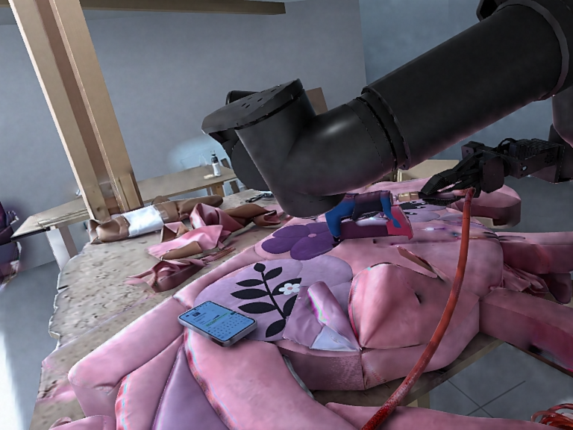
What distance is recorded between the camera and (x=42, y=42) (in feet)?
4.897

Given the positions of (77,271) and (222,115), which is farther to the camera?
(77,271)

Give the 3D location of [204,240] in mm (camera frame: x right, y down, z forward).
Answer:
(-299, 91, 1263)

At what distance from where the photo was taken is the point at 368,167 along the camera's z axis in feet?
0.958

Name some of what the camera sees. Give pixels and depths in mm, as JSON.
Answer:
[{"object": "smartphone", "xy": [217, 325], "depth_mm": 622}, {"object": "blue pneumatic stapler", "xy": [364, 203], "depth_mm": 834}]

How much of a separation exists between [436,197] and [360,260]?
0.214 meters

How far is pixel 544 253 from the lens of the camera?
0.776m

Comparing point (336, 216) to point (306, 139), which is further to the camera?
point (336, 216)

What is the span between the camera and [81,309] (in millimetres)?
1010

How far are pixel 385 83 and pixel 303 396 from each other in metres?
0.404

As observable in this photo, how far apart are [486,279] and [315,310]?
0.340 metres

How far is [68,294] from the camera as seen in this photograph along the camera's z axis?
1122 mm

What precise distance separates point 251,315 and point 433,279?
0.339 metres

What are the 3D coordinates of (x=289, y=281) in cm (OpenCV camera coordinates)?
(0.7, 14.5, 76.2)

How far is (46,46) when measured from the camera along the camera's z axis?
1.505 meters

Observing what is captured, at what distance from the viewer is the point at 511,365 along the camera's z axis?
68.44 inches

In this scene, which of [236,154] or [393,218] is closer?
[236,154]

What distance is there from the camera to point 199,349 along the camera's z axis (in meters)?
0.585
